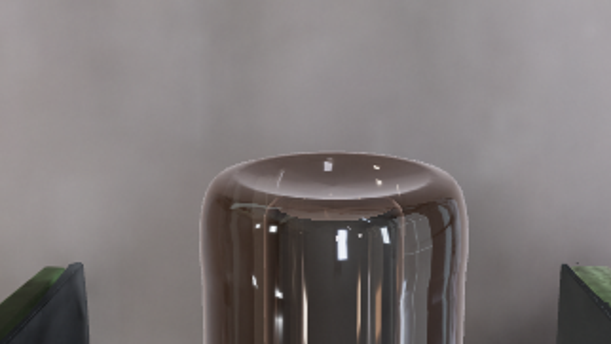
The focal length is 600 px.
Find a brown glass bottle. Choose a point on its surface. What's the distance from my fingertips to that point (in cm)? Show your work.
Where the fingertips would meet: pixel (328, 292), depth ≈ 12.2 cm
Brown glass bottle: pixel (380, 339), depth ≈ 9.7 cm
Ahead = object depth - fingertip depth = 9.7 - 12.2 = -2.5 cm
Right of the fingertips ≈ 0.9 cm
Down from the fingertips ≈ 0.0 cm
Straight-line distance = √(ahead² + right² + down²) = √((-2.5)² + 0.9² + 0.0²) = 2.7 cm
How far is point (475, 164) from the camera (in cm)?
14.6
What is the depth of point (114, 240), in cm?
14.8
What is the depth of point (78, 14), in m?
0.14
